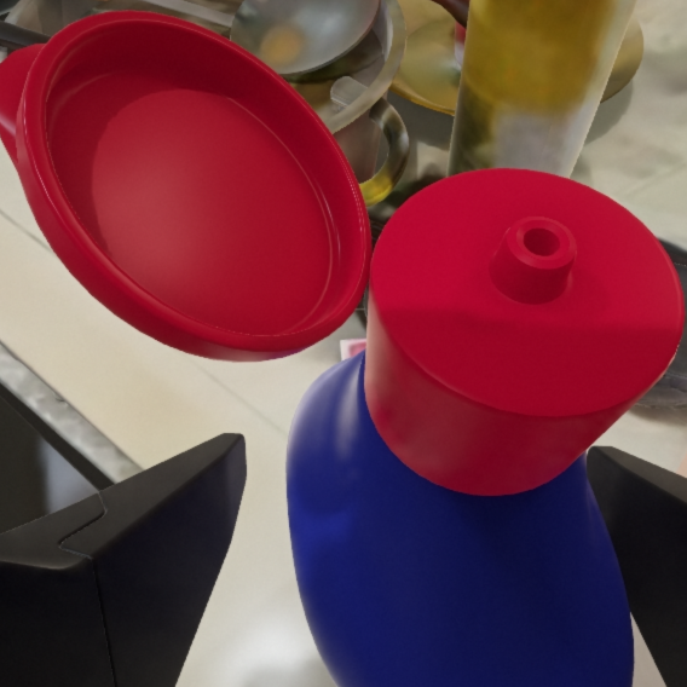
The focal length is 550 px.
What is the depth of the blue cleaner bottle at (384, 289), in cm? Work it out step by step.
Physical span: about 8.2 cm
Opposite edges: (218, 33), (633, 673)
Apparent span = sqrt((633 - 218)^2 + (673 - 33)^2) = 763 px
Depth = focal length * physical span / apparent span = 550 * 8.2 / 763 = 5.9 cm
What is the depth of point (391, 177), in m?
0.275
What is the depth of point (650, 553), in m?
0.087
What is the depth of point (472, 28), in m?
0.270
